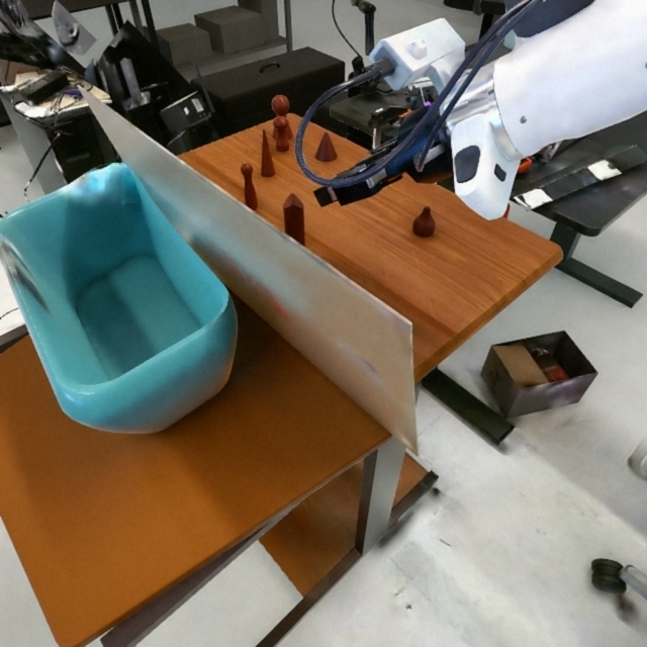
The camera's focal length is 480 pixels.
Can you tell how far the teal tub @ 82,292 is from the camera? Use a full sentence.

The image puts the teal tub @ 82,292 at a depth of 80.8 centimetres.

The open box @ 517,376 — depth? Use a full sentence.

From the lens, the open box @ 517,376 is about 126.5 centimetres away.

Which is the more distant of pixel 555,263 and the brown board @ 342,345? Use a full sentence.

Of pixel 555,263 and the brown board @ 342,345, the one farther from the camera is pixel 555,263.

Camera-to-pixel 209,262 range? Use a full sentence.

As far as I can tell, pixel 209,262 is 77.7 centimetres from the camera.

